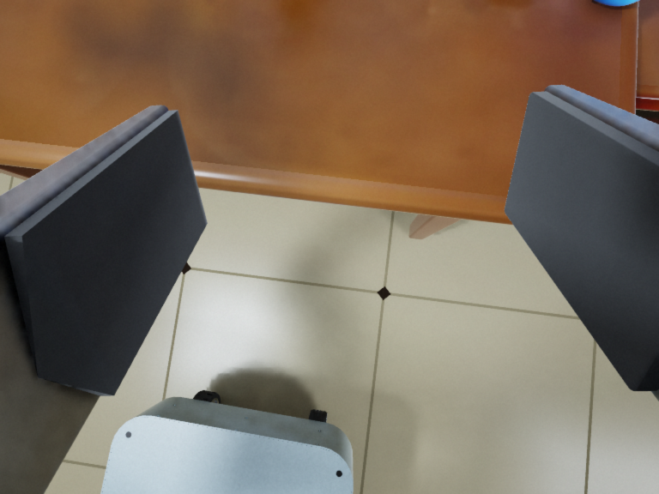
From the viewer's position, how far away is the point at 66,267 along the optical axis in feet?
0.163

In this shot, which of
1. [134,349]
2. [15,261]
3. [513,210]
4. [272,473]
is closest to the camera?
[15,261]

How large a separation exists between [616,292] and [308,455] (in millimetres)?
835

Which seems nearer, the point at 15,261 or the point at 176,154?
the point at 15,261

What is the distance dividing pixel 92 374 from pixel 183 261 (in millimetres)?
33

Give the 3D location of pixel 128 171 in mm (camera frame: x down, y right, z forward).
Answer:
(-12, -33, 64)

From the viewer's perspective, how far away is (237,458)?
78.9 centimetres

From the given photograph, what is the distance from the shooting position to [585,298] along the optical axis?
0.064 meters

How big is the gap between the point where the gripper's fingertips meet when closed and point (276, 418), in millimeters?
917

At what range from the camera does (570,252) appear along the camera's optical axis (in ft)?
0.224

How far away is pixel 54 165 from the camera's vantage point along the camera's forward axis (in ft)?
0.189

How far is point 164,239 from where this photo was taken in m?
0.076

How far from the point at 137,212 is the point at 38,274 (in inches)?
0.92

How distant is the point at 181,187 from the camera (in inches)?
3.34

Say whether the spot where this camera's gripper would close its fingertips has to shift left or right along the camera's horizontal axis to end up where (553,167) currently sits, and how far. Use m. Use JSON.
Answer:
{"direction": "right", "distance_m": 0.036}

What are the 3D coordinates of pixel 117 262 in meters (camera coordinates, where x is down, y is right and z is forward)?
(0.002, -0.032, 0.061)

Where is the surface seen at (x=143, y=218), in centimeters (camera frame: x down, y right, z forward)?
(-0.5, -3.2, 6.9)

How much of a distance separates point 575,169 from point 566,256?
1.5cm

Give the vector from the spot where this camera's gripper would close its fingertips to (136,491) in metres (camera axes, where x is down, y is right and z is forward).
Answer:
(0.508, -0.390, 0.701)

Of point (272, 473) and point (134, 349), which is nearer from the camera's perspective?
point (134, 349)

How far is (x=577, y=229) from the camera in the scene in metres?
0.066

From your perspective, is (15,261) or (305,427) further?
(305,427)

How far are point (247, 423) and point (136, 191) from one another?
879mm

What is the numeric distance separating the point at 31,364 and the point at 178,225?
0.134 feet

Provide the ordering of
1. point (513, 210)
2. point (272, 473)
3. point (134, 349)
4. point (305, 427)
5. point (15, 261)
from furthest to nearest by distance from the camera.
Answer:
point (305, 427)
point (272, 473)
point (513, 210)
point (134, 349)
point (15, 261)

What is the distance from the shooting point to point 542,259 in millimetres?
78

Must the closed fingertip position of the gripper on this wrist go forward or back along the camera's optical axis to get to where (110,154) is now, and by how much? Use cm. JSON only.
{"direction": "back", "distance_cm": 2.7}
